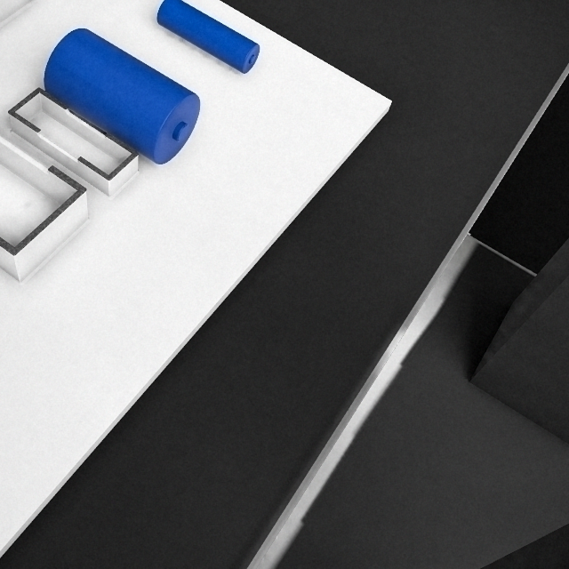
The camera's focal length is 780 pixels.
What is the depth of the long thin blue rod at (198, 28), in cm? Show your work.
Actual size: about 5.2 cm
Edges: (160, 6), (255, 61)
Size in the image = sqrt((255 - 160)^2 + (61 - 6)^2) = 110 px
Depth = focal length * actual size / size in the image = 780 * 5.2 / 110 = 36.9 cm
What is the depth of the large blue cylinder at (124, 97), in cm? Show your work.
Actual size: about 6.5 cm
Edges: (51, 54), (189, 136)
Size in the image = sqrt((189 - 51)^2 + (136 - 54)^2) = 161 px
Depth = focal length * actual size / size in the image = 780 * 6.5 / 161 = 31.5 cm
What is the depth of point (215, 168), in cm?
33.6
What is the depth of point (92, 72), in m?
0.315
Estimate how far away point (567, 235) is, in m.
1.446
